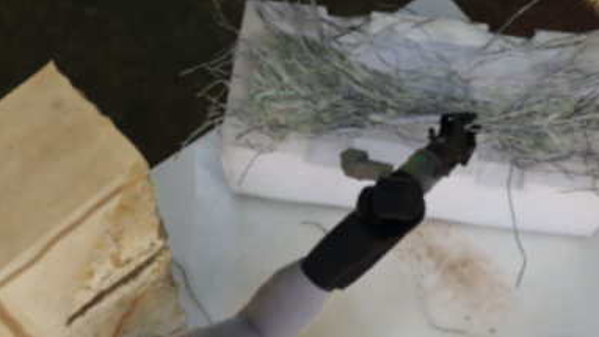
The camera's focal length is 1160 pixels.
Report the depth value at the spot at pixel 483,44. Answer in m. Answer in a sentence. In camera coordinates, the spot at pixel 483,44 has a depth of 1.98 metres.
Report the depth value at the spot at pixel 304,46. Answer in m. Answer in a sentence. In camera coordinates, the spot at pixel 304,46 has a depth of 1.96 metres.
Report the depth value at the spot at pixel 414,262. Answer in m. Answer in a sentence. In camera coordinates, the spot at pixel 414,262 has a depth of 2.02 metres.
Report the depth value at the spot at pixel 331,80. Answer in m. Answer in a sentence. In camera coordinates, the spot at pixel 331,80 has a depth of 1.99 metres.
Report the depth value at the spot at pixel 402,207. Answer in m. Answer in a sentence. In camera coordinates, the spot at pixel 402,207 has a depth of 1.66 metres.
